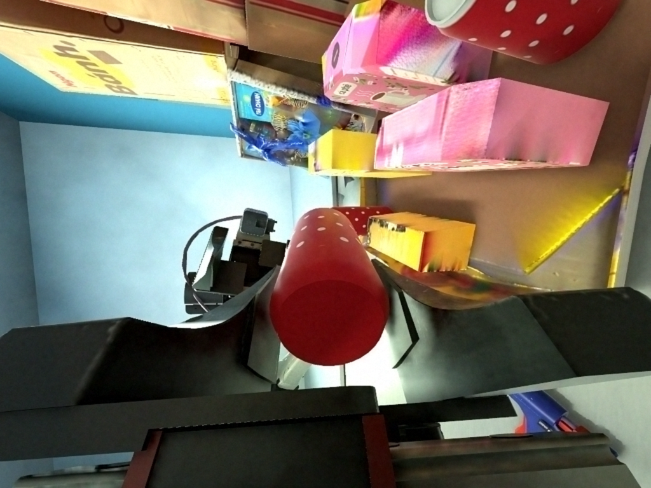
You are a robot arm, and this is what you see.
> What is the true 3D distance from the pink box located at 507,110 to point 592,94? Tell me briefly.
~0.118 metres
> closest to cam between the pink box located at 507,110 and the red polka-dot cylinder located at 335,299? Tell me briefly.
The red polka-dot cylinder is nearer the lens.
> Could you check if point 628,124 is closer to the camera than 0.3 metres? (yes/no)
Yes
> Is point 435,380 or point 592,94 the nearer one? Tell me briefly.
Should be point 435,380.
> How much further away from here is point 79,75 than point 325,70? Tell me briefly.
Depth difference is 0.189 metres.
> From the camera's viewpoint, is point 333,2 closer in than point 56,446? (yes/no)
No
